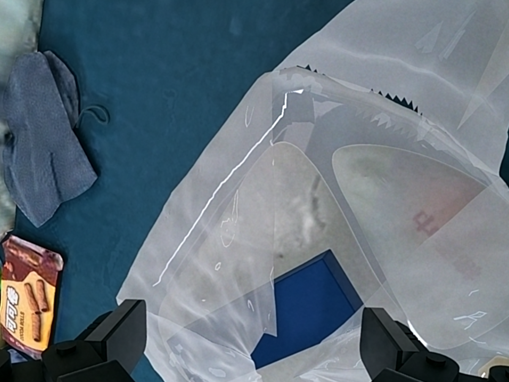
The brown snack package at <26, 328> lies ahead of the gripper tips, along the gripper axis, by 286 millimetres.
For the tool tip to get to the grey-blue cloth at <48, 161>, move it 227 millimetres to the left, 65 millimetres up and 262 millimetres forward.
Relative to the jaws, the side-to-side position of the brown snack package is 289 millimetres to the left.
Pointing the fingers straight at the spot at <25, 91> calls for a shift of 242 millimetres to the left and 137 millimetres up.
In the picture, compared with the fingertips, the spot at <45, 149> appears higher.
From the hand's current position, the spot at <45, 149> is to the left.
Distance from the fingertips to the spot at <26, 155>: 383 millimetres.
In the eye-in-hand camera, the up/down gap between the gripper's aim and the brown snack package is 138 millimetres down.
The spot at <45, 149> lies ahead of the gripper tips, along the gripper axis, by 263 millimetres.
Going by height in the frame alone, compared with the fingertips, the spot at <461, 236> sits higher.
